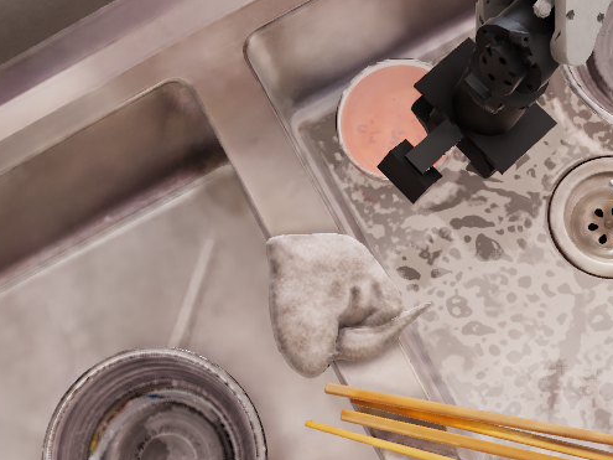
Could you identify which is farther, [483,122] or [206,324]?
[206,324]

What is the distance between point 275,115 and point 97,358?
13.84 inches

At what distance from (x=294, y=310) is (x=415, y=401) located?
0.110 metres

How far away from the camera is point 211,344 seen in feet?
3.930

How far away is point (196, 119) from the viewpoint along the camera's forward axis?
1.111 m

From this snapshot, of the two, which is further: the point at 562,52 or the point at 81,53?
the point at 81,53

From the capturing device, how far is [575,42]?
0.886 meters

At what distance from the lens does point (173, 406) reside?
117.7 centimetres

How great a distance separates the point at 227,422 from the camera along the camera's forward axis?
1163 mm

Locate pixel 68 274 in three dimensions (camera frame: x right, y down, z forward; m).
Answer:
(-0.232, 0.044, 1.227)

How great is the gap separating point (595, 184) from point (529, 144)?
0.642 ft

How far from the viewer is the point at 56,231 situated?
3.906ft

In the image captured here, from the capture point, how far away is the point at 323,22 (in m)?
1.058

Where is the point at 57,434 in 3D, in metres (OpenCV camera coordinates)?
(-0.225, 0.185, 1.133)

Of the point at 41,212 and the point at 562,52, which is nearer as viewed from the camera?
the point at 562,52

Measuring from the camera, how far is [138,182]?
1180 mm

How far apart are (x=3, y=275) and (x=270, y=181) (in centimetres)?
37.1
